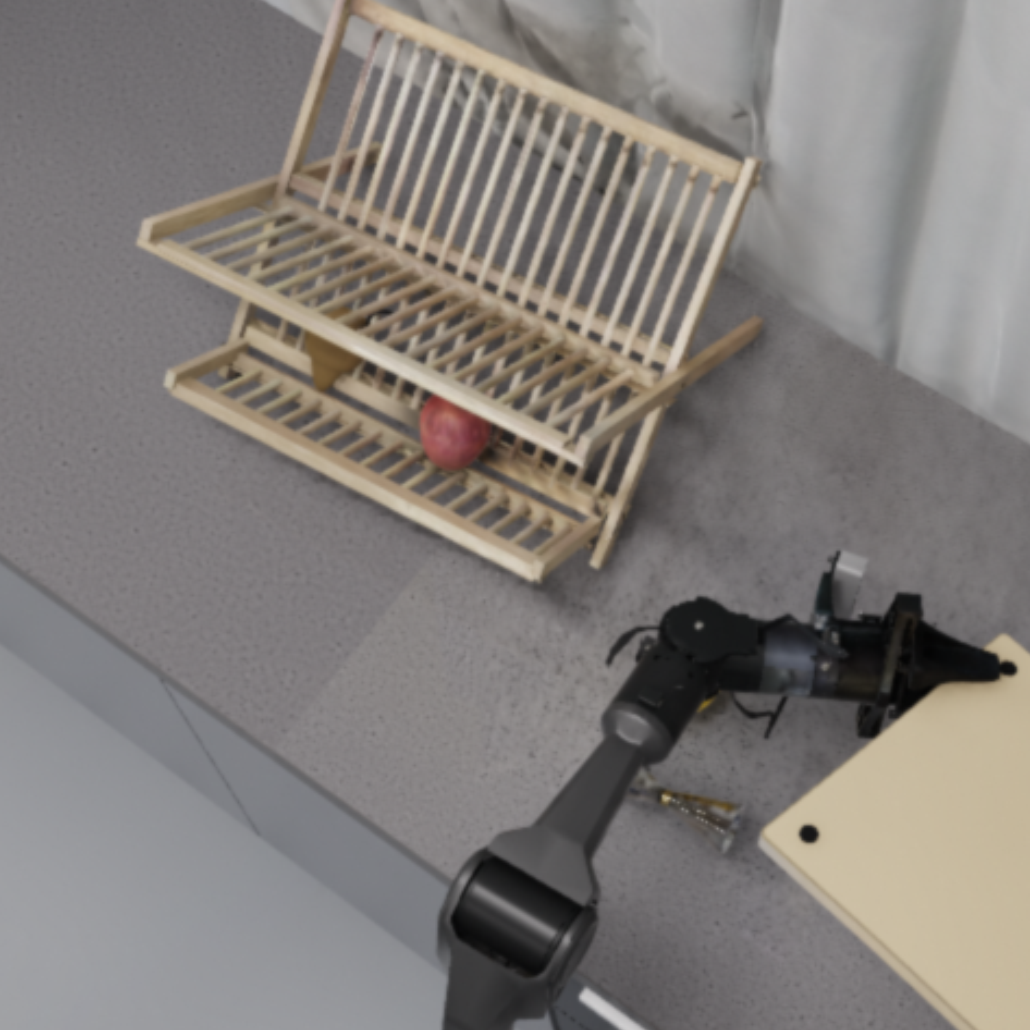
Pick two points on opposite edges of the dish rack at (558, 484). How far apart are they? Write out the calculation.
Physical size ≈ 39.6 cm
Opposite edges: (344, 483), (553, 80)
Size in the image = √((553 - 344)² + (483 - 80)²) = 454 px
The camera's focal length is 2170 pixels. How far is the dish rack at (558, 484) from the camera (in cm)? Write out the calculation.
Distance = focal length × physical size / size in the image = 2170 × 39.6 / 454 = 189.3 cm
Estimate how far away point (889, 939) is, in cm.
148.5
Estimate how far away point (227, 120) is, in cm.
221.9
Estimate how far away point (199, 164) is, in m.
2.20
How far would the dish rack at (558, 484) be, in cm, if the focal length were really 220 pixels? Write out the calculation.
Distance = focal length × physical size / size in the image = 220 × 39.6 / 454 = 19.2 cm
